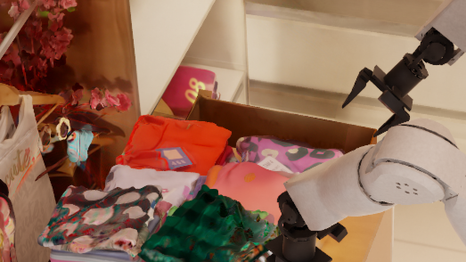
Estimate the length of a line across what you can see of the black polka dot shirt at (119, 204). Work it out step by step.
True size ~ 21.6 cm
Edges: (50, 218), (163, 196)
Apparent size = sqrt((163 - 50)**2 + (218 - 196)**2) = 115 px
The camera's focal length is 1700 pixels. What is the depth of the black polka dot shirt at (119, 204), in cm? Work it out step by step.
Distance = focal length * true size / apparent size = 1700 * 21.6 / 115 = 319.3 cm
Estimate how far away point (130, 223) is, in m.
3.124
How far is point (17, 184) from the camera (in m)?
3.946
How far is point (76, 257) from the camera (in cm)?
316.6
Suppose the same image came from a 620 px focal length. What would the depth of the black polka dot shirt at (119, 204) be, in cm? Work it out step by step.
Distance = focal length * true size / apparent size = 620 * 21.6 / 115 = 116.5 cm
